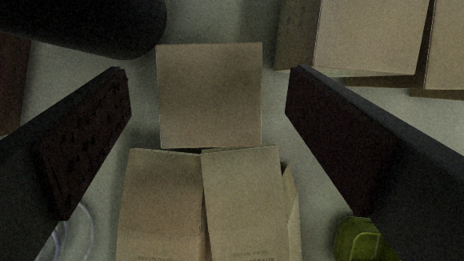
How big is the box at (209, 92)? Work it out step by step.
True size: about 4.8 cm
Edge pixels: (208, 43), (211, 147)
Size in the image = sqrt((211 - 208)^2 + (147 - 43)^2) = 104 px
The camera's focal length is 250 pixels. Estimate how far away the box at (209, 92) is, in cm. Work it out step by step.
Distance from the camera = focal length * true size / size in the image = 250 * 4.8 / 104 = 11.5 cm
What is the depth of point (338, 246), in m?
0.195
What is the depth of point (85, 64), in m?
0.182
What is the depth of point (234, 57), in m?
0.115
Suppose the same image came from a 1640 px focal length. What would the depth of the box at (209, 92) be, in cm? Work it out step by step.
Distance from the camera = focal length * true size / size in the image = 1640 * 4.8 / 104 = 75.7 cm
